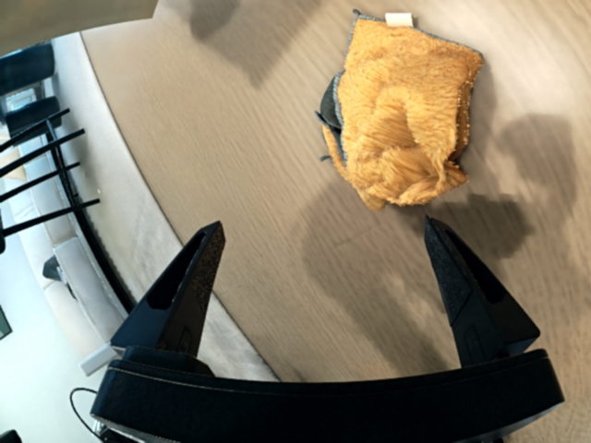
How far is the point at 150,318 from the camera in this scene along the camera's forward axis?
73 mm

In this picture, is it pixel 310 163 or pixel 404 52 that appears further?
pixel 310 163

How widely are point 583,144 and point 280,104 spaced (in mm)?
268

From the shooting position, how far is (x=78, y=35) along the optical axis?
60.2 cm

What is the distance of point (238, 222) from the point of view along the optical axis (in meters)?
0.414

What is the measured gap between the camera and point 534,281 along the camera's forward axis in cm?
17.6

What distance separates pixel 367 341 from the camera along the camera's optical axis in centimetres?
34.5

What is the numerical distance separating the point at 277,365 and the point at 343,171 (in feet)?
1.658

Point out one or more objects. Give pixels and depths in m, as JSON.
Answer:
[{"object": "orange cloth", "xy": [384, 143], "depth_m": 0.183}]

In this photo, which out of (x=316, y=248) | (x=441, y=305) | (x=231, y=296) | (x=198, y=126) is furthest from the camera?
(x=231, y=296)

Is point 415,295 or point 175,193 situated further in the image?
point 175,193

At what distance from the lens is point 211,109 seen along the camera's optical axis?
341mm

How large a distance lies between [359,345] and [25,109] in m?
2.003

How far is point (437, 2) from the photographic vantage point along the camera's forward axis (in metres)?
0.140

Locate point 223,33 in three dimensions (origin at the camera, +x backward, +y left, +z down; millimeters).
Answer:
(-270, 82, -215)

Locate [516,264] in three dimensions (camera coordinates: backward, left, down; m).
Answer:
(-0.183, -0.182, 0.035)

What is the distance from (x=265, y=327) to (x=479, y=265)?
485 millimetres

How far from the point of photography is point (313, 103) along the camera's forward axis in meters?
0.247
